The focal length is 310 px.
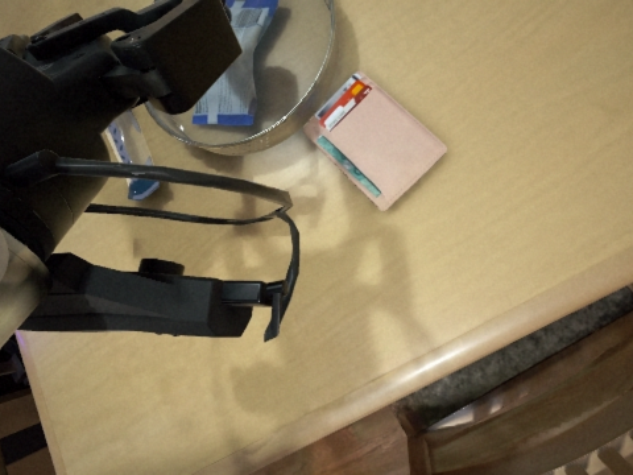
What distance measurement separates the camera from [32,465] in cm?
138.0

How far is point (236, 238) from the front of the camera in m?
0.311

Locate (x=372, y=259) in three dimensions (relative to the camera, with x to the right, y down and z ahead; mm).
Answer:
(50, 19, 267)

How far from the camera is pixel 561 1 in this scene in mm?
240

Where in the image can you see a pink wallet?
(381, 140)

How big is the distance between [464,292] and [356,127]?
0.166 metres

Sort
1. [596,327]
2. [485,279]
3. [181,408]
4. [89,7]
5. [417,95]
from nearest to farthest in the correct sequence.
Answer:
1. [485,279]
2. [417,95]
3. [181,408]
4. [89,7]
5. [596,327]

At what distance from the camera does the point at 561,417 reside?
43.7cm

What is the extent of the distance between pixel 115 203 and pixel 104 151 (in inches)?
10.13

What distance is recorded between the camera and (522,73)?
0.800 feet

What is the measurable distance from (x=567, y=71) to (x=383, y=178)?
0.169 m

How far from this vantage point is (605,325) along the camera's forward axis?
1.536ft

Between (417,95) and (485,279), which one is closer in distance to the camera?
(485,279)

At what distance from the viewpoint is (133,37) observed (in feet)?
0.393

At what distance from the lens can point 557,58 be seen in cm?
23.7

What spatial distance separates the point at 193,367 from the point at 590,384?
572 mm

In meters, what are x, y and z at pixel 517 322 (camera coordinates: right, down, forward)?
(0.156, 0.066, 0.227)

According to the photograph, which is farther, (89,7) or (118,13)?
(89,7)
